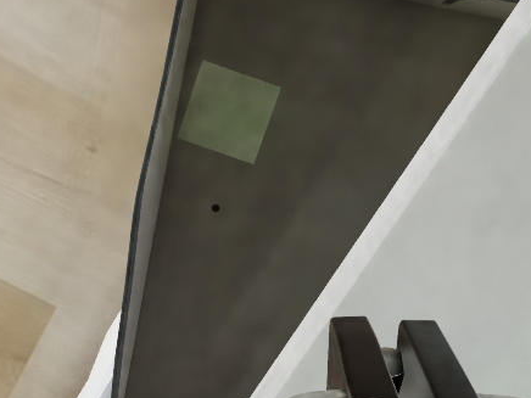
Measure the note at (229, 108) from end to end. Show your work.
True size ≈ 4.9 cm
Edges: (215, 150), (242, 73)
Size in the image = √((242 − 215)² + (150 − 73)²) = 82 px
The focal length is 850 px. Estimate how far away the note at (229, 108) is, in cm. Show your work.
Depth = focal length × true size ÷ size in the image = 850 × 4.9 ÷ 82 = 50.8 cm
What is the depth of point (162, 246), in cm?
53.7
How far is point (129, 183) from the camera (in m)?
0.932
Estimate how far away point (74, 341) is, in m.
0.990
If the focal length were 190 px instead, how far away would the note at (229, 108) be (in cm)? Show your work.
Depth = focal length × true size ÷ size in the image = 190 × 4.9 ÷ 82 = 11.4 cm
